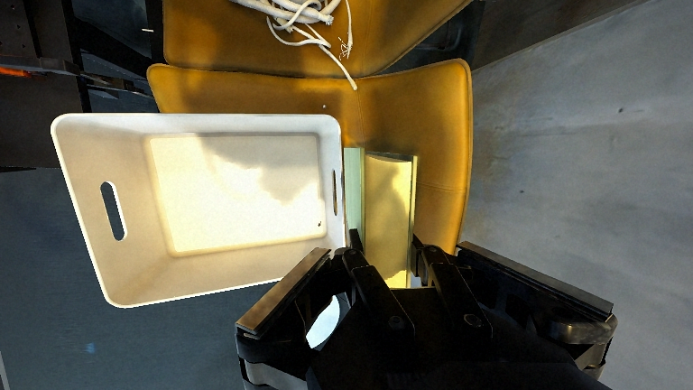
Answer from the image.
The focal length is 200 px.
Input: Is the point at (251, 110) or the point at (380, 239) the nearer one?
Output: the point at (380, 239)
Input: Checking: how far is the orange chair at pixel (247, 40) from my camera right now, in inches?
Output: ~16.2 in
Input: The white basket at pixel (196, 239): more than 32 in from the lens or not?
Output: no
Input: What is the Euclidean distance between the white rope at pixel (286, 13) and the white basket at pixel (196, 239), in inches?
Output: ~20.5 in
